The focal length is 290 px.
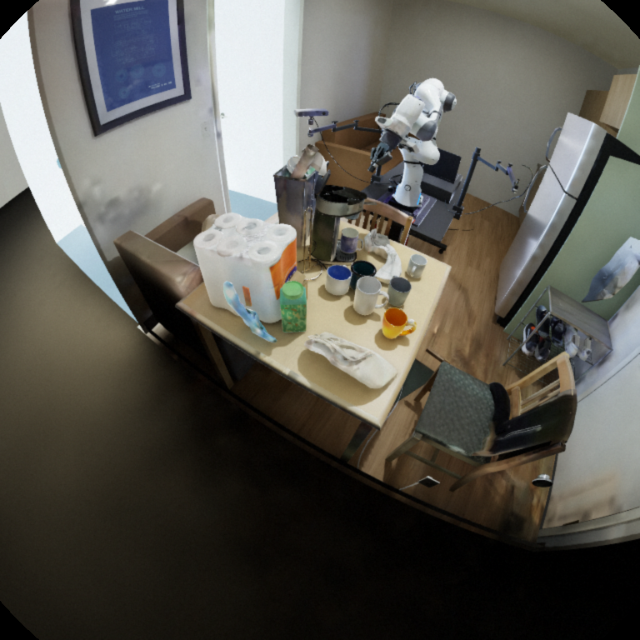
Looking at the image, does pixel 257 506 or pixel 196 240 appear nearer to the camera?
pixel 196 240

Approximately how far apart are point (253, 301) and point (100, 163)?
3.766 ft

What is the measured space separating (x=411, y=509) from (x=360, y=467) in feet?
1.266

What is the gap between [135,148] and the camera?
118.0cm

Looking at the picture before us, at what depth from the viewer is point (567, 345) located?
4.768 ft

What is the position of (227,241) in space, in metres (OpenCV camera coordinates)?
(-0.296, -0.251, 0.882)

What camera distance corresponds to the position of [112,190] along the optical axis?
119.0 centimetres

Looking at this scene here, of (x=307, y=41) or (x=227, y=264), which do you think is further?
(x=307, y=41)

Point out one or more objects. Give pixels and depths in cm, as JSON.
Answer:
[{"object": "blue patterned mug", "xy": [346, 242], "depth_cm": 125.6}, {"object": "tall white mug", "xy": [372, 289], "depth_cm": 110.0}, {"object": "grey mug", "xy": [399, 297], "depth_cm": 109.9}, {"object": "coffee machine", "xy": [327, 207], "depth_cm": 105.7}]

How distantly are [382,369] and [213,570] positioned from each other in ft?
4.486

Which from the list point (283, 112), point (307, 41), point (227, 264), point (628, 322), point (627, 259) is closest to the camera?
point (227, 264)

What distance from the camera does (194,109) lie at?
1353 millimetres

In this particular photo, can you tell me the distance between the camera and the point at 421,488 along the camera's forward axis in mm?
1372

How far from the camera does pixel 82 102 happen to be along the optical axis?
0.763 metres

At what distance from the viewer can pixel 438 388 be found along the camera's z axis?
1.252 m

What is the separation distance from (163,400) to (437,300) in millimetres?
1673

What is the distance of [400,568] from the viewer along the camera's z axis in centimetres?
110.8

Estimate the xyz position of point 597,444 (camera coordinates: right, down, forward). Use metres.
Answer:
(1.630, 0.733, 1.061)
